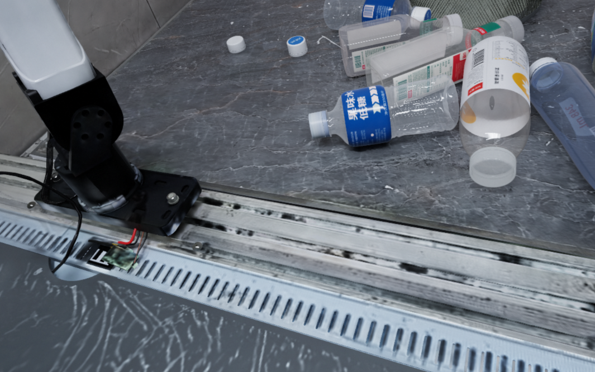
Q: Of the mesh bin at [532, 8] and the white plastic bottle at [506, 118], which is a longer way from the camera?
A: The mesh bin.
Q: More than 19 centimeters between the camera and pixel [106, 211]? (yes/no)
A: Yes.
Q: Tell me how far into the scene pixel [3, 21] sits, measured from the camera.
A: 33.3 centimeters.
Q: Judging from the image, how far is pixel [5, 124] from pixel [3, 21]?
A: 42.9 centimeters.
Q: Pixel [388, 154] closer than pixel [327, 348]? (yes/no)
A: No.
Q: Of the two, pixel [76, 196] and pixel [5, 124], which is closest to the camera?
A: Pixel [76, 196].
Q: Length of the straight line joining the mesh bin at [532, 8] and pixel [106, 211]?
A: 61.8 centimeters.
Q: Quick sanity check: pixel [63, 259] more than 87 centimeters out from the camera? (yes/no)
A: No.
